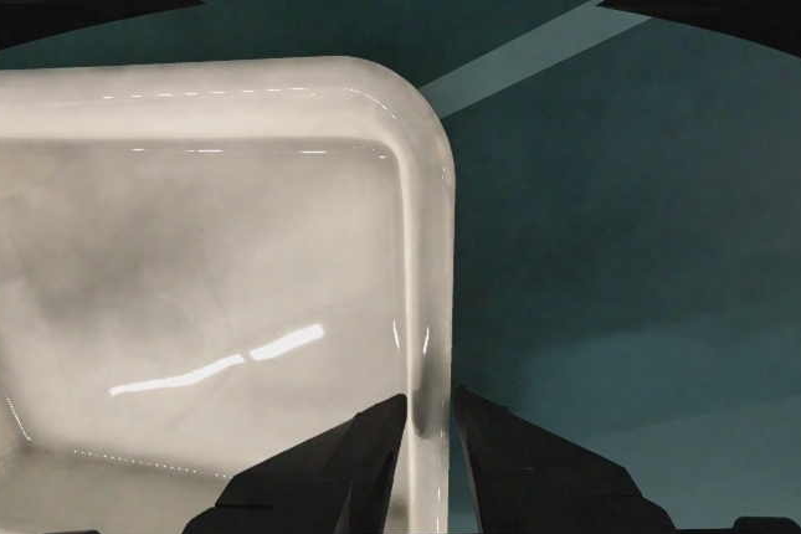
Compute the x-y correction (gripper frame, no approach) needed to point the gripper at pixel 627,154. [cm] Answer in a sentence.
The gripper should go 6.4 cm right and 8.6 cm up.
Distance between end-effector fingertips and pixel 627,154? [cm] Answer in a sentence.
Distance is 10.9 cm.
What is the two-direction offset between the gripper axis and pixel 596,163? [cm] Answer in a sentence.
Slide 5.5 cm right and 8.3 cm up.
